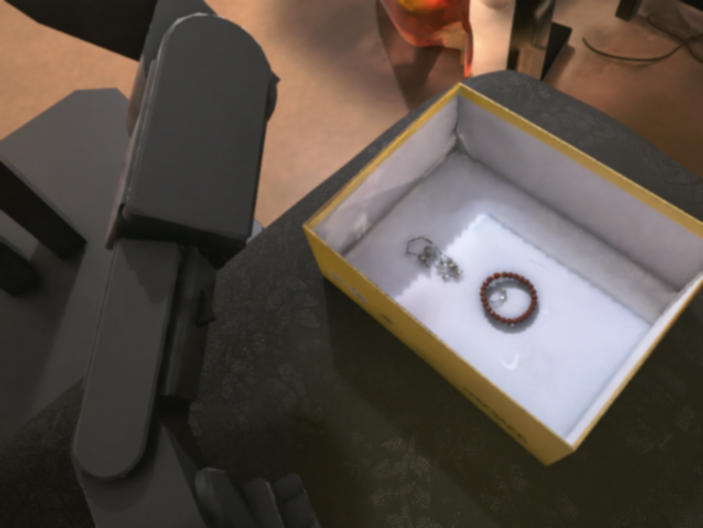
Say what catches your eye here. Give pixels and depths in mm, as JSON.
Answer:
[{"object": "yellow box", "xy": [549, 199], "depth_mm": 637}, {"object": "silver chain necklace", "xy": [426, 258], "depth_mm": 619}, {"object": "red bead bracelet", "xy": [503, 274], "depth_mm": 602}]

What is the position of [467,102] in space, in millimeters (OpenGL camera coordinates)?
(131, 183, -618)

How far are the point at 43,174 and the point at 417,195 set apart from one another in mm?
746

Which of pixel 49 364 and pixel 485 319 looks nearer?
pixel 485 319

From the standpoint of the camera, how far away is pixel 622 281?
596 millimetres

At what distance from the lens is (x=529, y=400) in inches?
21.62

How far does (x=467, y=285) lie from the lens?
0.612 metres

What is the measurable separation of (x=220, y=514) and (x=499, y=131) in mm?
481

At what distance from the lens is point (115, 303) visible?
0.348m

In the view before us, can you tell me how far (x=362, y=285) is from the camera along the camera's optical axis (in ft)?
1.761

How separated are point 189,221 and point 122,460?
0.148 metres

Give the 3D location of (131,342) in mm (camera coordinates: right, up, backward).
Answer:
(-137, -49, -340)

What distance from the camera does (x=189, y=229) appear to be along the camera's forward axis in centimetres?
35.5

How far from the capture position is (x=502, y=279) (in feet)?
2.007

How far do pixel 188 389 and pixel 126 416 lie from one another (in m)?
0.052

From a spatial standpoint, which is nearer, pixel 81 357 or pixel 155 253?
pixel 155 253

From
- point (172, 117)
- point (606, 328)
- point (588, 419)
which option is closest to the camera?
point (172, 117)

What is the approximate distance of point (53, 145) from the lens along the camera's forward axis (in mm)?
1049
